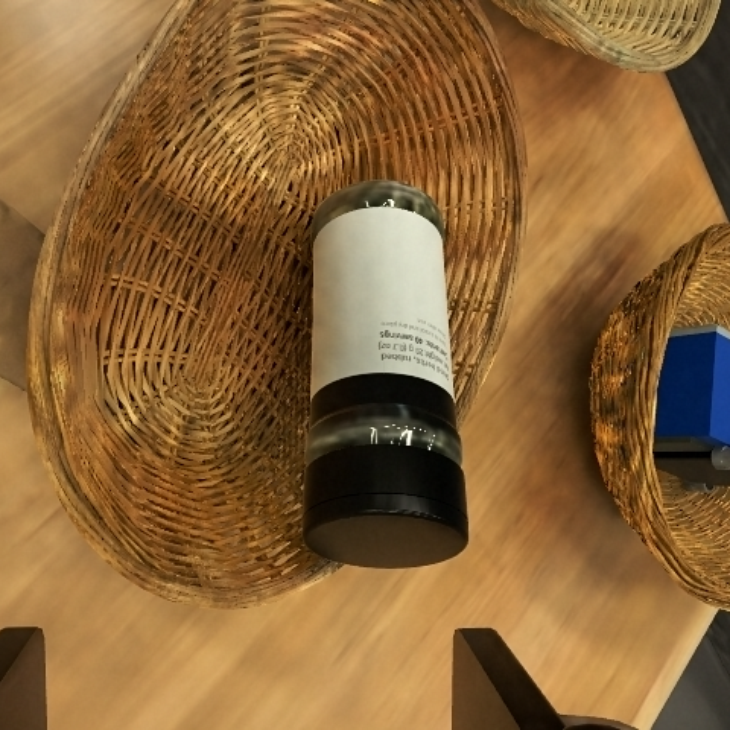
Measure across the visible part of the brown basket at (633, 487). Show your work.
Real size ≈ 17.0 cm
Edges: (720, 223), (720, 607)
Apparent size = 607 − 223 = 384 px
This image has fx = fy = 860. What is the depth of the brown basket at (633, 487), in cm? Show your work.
Distance = focal length × real size ÷ apparent size = 860 × 17.0 ÷ 384 = 38.1 cm
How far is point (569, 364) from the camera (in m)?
0.42
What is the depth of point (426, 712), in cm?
36.5
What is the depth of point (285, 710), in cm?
32.6
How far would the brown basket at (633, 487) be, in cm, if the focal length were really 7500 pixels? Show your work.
Distance = focal length × real size ÷ apparent size = 7500 × 17.0 ÷ 384 = 332.0 cm
